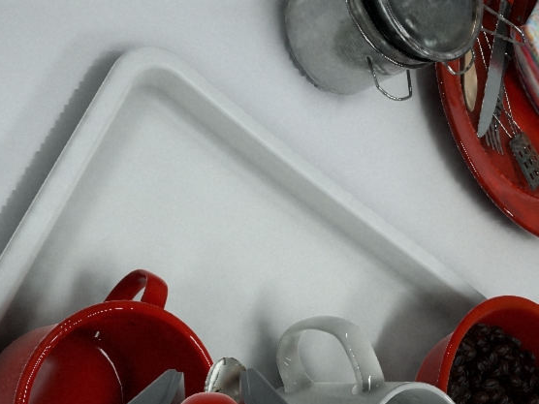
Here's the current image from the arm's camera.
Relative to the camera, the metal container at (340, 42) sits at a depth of 45.4 cm.
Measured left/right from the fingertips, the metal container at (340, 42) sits 7.4 cm to the right.
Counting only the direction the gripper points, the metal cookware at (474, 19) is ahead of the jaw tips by 36.1 cm.
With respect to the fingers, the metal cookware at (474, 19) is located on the right.
